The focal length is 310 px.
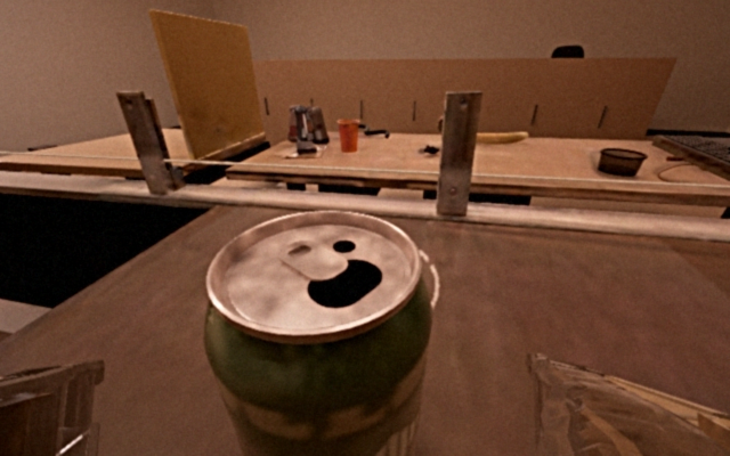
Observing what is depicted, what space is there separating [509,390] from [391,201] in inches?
14.79

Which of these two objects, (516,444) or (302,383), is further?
(516,444)

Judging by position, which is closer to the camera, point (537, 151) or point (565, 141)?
point (537, 151)

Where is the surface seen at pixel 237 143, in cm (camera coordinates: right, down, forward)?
(-44.7, -29.9, 107.8)

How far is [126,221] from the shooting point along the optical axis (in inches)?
23.33

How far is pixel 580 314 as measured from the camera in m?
0.235

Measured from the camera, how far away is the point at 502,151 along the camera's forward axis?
97.4 centimetres

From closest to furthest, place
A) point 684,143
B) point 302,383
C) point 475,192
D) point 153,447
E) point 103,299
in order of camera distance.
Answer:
point 302,383, point 153,447, point 103,299, point 475,192, point 684,143

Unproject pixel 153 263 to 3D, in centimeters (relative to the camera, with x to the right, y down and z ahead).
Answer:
(-20.4, 3.5, 29.5)

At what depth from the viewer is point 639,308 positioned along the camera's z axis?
0.240 meters

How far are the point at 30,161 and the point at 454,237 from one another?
4.009 ft

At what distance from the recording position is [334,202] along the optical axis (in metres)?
0.523

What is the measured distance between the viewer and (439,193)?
46.0cm

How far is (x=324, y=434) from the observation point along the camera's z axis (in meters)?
0.069

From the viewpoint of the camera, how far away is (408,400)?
8.0 centimetres

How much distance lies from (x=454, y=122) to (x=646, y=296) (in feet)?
0.909

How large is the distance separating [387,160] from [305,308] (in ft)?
2.781
